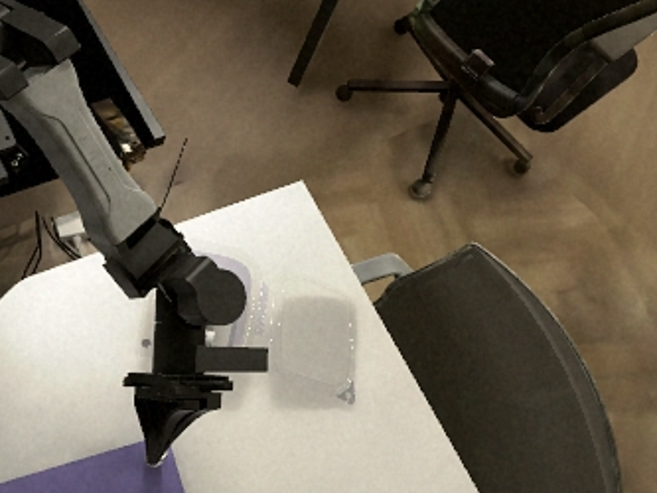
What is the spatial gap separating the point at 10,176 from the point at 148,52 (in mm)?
1199

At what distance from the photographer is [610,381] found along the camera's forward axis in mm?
2180

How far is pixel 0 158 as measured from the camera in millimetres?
1058

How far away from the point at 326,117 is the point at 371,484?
1.40 metres

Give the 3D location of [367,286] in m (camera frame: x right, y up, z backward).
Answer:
(0.105, -0.110, -2.058)

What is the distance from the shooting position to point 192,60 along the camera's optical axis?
218.9 centimetres

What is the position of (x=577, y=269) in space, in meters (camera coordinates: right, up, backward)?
(0.737, -0.067, -2.312)

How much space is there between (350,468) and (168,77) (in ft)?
4.69

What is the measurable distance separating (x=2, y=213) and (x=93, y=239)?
3.939ft

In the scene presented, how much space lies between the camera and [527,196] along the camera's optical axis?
7.782 feet

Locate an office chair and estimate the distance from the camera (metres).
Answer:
(549, 10), 1.664 metres

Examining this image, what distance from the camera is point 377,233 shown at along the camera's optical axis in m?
2.14

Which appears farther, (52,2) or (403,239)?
(403,239)

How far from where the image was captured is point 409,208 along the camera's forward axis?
2.21m

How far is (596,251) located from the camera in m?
2.37

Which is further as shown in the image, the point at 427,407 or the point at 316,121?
the point at 316,121

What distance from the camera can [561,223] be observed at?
2367 mm
